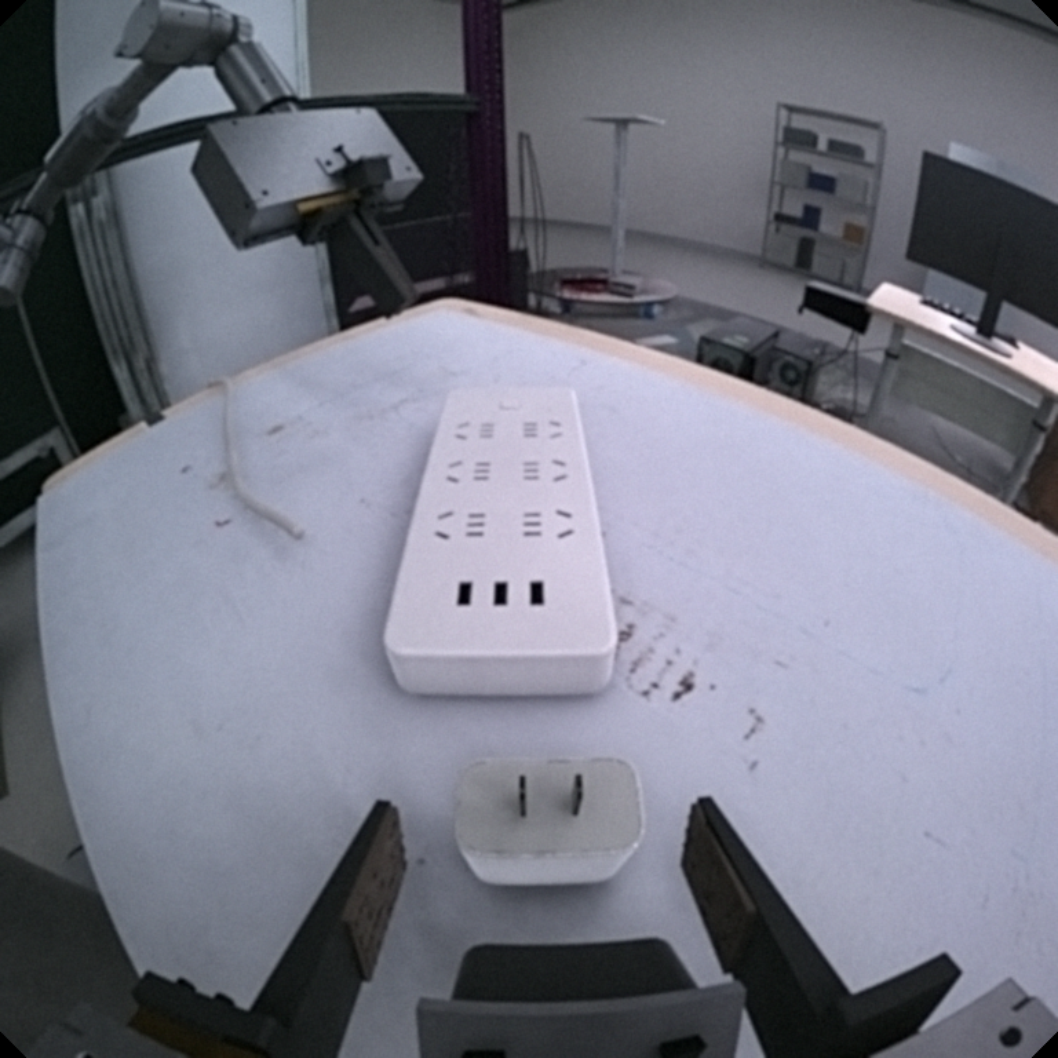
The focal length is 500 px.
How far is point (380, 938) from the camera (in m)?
0.09
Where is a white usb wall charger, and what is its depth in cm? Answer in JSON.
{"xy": [502, 835], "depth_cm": 10.6}
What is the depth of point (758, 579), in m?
0.23
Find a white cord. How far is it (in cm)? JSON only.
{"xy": [281, 520], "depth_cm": 24.9}
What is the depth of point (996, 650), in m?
0.19
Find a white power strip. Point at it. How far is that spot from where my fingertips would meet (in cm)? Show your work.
Where the fingertips would meet: at (545, 844), depth: about 12.0 cm
White power strip: at (480, 566), depth: about 20.4 cm
Ahead = object depth - fingertip depth = 20.4 - 12.0 = 8.4 cm
Right of the fingertips: about -2.4 cm
Down from the fingertips: about -7.2 cm
Straight-line distance = sqrt(ahead^2 + right^2 + down^2) = sqrt(8.4^2 + (-2.4)^2 + (-7.2)^2) = 11.3 cm
